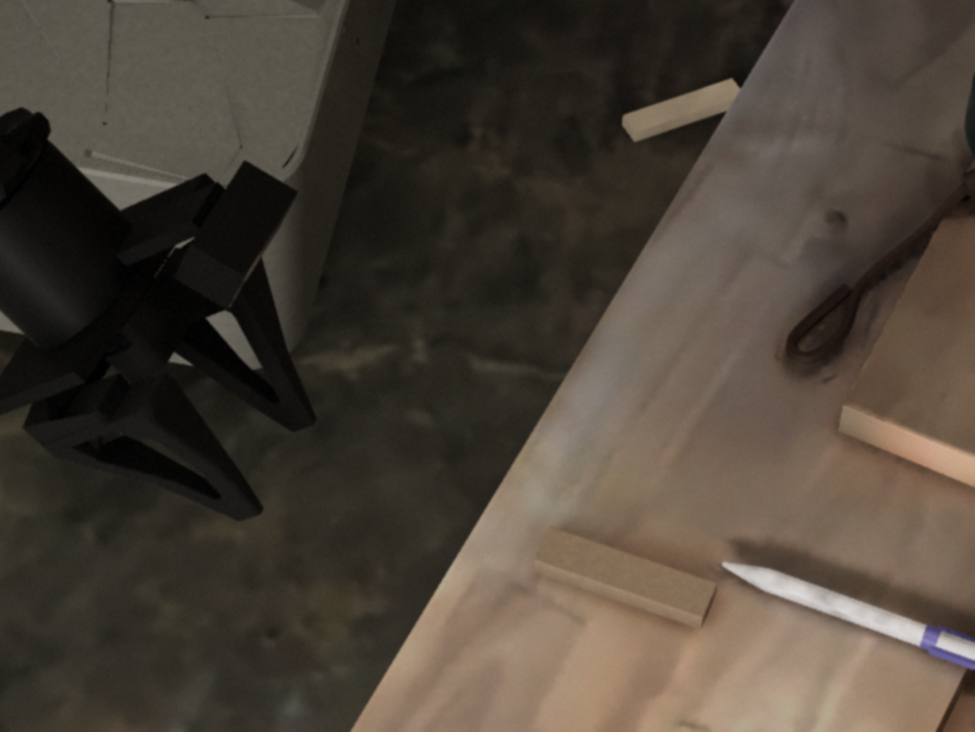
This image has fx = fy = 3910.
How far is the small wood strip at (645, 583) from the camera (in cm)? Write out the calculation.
Physical size ≈ 7.1 cm
Opposite edges: (540, 548), (711, 606)
Apparent size = √((711 - 540)² + (606 - 548)²) = 181 px
Depth = focal length × physical size / apparent size = 3910 × 7.1 / 181 = 153.4 cm
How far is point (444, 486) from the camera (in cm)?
262.7
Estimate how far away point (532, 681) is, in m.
1.512
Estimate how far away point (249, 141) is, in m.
2.504
